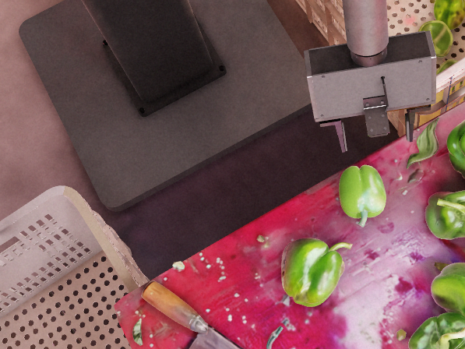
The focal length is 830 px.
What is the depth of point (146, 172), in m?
1.620
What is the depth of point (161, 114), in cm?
165.6
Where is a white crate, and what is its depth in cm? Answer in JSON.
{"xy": [123, 265], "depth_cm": 130.0}
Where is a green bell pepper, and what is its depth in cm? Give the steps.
Location: (361, 181)
Edges: (356, 165), (366, 217)
Size in the image = sqrt((366 - 356)^2 + (217 - 165)^2) = 53 px
Real size: about 7.5 cm
Depth = focal length * real size / size in the image = 830 * 7.5 / 53 = 117.5 cm
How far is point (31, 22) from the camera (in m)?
1.754
